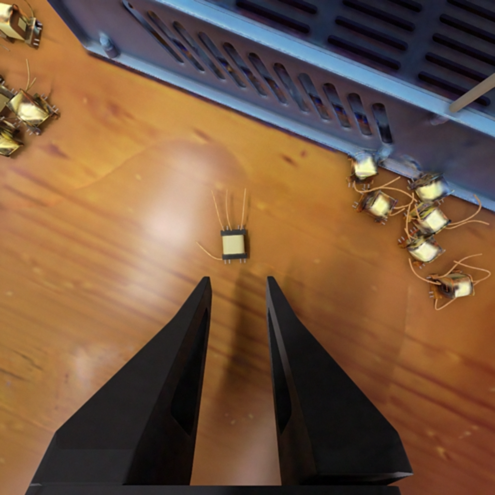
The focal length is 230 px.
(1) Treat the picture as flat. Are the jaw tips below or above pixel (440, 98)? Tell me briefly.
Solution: The jaw tips appear below pixel (440, 98) in the picture.
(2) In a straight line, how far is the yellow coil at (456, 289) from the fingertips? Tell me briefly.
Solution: My estimate: 5.6 inches.
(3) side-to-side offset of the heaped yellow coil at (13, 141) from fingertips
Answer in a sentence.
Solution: It comes to 5.7 inches left.
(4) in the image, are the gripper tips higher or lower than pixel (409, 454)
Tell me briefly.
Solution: In the image, the gripper tips appear higher than pixel (409, 454).
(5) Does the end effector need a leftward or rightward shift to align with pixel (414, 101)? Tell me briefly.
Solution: Easy: right.
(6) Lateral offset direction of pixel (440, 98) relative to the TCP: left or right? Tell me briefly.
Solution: From what I can see, right.
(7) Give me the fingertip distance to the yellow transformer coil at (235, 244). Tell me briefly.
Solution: 1.3 inches away.
